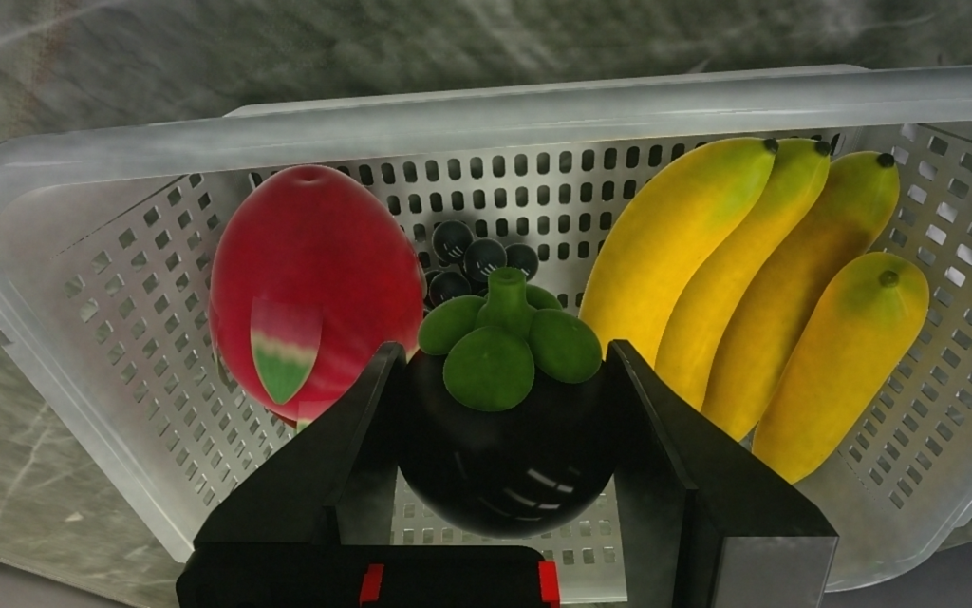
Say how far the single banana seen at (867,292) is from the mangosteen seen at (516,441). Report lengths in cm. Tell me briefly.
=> approx 14.7cm
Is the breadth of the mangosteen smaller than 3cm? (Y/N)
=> N
